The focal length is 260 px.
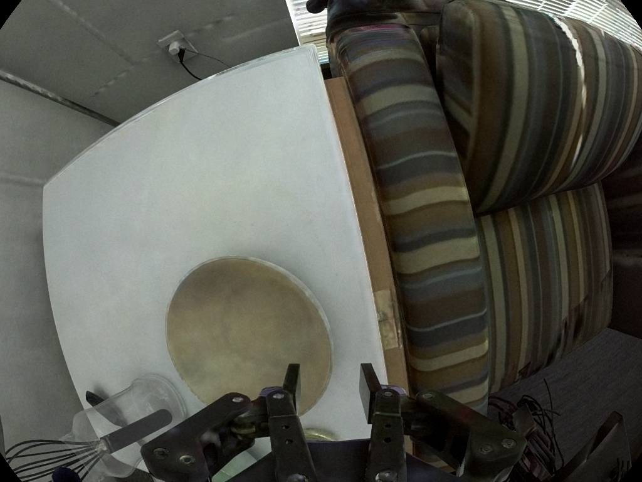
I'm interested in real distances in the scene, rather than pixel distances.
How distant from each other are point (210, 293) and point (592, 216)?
82.9cm

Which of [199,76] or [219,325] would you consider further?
[199,76]

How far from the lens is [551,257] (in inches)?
16.98

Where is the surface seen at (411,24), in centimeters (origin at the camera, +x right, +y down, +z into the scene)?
(21.6, -51.6, 45.6)

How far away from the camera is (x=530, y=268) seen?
17.31 inches

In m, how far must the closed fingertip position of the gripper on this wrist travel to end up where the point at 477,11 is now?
0.358

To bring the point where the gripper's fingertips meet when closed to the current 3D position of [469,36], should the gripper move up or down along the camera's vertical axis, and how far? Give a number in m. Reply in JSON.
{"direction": "up", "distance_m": 0.303}

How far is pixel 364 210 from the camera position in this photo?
0.285 metres

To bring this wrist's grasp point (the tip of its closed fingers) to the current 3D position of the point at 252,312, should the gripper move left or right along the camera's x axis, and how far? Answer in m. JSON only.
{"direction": "left", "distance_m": 0.076}

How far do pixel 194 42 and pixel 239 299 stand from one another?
2.419 feet

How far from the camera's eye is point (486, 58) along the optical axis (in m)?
0.201

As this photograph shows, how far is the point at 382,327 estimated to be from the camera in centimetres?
28.1

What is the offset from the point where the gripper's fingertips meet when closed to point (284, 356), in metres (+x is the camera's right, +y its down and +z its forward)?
(-0.044, 0.032, 0.100)

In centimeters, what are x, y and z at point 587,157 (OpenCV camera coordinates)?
(49.1, -15.3, 29.3)

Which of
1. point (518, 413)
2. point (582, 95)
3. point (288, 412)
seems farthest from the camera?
point (518, 413)

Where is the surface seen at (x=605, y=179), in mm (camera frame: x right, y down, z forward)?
(782, -168, 409)

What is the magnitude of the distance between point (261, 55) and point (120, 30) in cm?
44.6

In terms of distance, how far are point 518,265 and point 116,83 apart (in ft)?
3.968

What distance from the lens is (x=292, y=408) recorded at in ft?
0.317

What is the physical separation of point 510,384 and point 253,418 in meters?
0.642

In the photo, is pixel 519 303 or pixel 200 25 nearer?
pixel 519 303

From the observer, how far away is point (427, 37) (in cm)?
35.1

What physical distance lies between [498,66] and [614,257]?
70.2 centimetres

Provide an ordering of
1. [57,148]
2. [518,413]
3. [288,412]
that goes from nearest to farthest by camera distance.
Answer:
[288,412], [518,413], [57,148]

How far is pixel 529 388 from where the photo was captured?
81.6 cm

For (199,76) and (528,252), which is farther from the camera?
(199,76)

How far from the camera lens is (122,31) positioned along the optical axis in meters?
0.389
